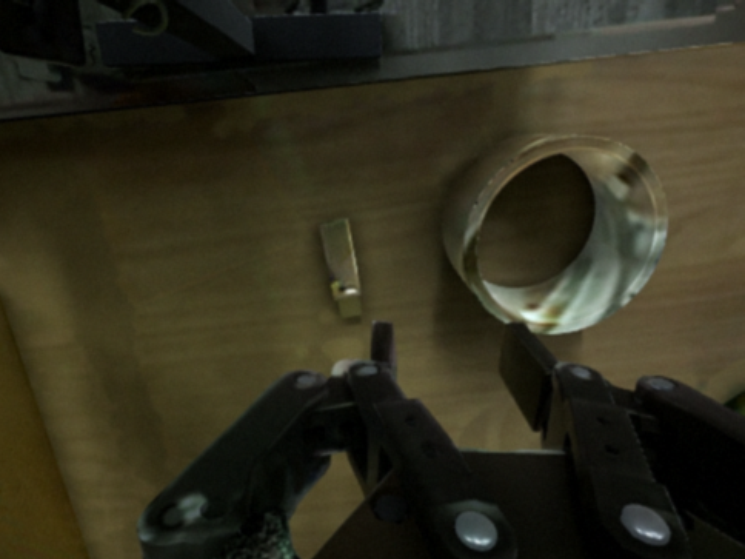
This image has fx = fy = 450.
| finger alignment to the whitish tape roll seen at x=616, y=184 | 3.4 inches to the right, 2.1 inches up |
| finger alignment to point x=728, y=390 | 7.8 inches to the right, 3.0 inches down |
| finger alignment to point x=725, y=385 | 7.7 inches to the right, 2.9 inches down |
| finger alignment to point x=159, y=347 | 6.1 inches to the left, 1.8 inches down |
